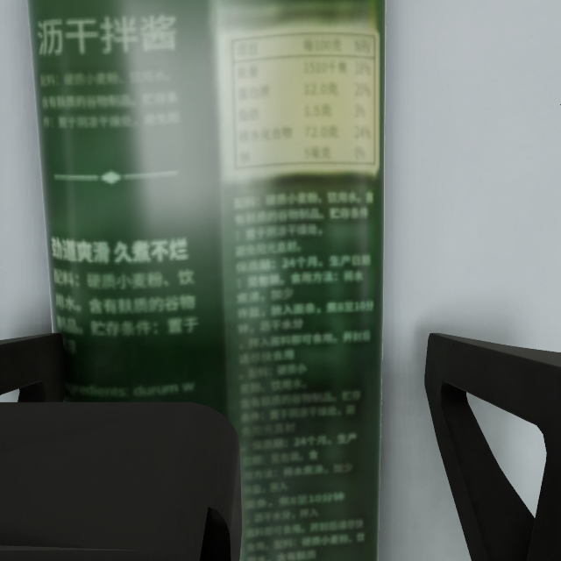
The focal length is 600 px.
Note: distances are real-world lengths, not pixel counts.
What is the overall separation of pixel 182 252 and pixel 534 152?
0.321 feet

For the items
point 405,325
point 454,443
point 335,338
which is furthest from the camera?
point 405,325

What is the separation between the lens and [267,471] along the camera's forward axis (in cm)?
15.1

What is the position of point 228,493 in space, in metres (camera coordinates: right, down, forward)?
(-0.005, 0.021, 0.059)

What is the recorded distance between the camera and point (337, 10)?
0.134 metres

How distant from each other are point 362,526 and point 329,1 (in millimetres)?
130

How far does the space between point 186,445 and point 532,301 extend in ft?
0.443

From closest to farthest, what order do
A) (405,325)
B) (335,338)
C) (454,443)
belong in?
(454,443) < (335,338) < (405,325)

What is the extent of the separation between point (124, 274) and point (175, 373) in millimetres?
27

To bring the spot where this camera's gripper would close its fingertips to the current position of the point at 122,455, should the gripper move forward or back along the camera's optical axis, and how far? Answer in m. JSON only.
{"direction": "back", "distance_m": 0.090}

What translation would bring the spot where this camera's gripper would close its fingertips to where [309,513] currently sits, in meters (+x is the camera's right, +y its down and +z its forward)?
(0.016, 0.041, 0.005)

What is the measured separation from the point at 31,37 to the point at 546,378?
0.130 metres

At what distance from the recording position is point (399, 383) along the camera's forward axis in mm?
172

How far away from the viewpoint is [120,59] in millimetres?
132

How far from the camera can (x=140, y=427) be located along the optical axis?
64mm

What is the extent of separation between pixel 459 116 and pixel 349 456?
0.094 m

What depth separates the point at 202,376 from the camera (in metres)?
0.145

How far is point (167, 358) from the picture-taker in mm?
143

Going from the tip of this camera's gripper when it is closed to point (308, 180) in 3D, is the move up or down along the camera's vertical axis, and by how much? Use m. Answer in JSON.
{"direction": "up", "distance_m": 0.042}

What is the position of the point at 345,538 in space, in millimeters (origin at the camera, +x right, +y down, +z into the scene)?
(17, 68, 158)

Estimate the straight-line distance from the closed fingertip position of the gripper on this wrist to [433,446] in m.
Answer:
0.066

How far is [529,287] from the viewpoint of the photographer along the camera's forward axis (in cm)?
16.8

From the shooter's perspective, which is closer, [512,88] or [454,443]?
[454,443]

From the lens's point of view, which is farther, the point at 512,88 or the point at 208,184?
the point at 512,88

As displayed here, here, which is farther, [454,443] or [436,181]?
[436,181]

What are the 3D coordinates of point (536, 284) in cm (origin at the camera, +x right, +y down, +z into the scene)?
(7.2, 0.1, 16.7)

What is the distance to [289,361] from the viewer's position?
147 millimetres
